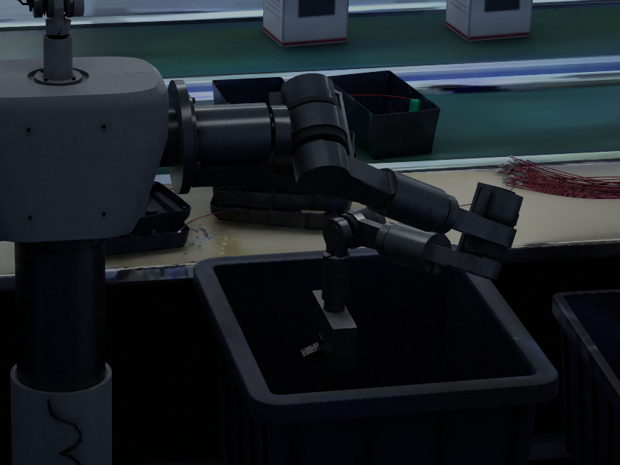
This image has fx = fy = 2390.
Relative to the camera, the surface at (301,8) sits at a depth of 5.58 m.
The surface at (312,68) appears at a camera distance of 5.46 m.
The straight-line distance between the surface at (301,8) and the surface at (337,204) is 1.20 m.
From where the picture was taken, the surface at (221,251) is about 4.40 m away.
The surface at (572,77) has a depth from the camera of 5.41 m.
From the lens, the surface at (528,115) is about 5.19 m away.
